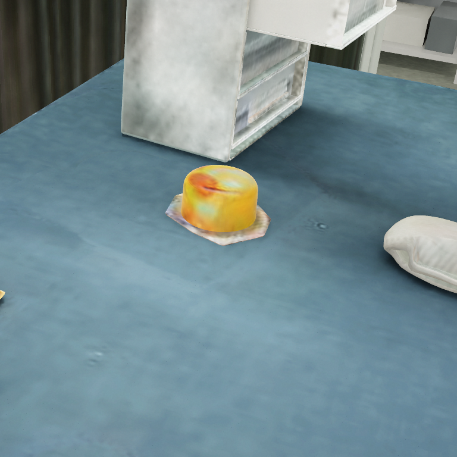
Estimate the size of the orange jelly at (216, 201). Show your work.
Real size ≈ 8.4 cm
Edges: (183, 182), (266, 229)
Size in pixels = √((266 − 183)² + (229 − 182)²) = 95 px
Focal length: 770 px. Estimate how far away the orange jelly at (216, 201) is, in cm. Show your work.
Distance = focal length × real size ÷ size in pixels = 770 × 8.4 ÷ 95 = 68.1 cm
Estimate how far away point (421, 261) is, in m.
0.625
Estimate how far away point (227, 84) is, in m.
0.751
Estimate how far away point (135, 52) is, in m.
0.781
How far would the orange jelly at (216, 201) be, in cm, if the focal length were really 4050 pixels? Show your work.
Distance = focal length × real size ÷ size in pixels = 4050 × 8.4 ÷ 95 = 358.1 cm
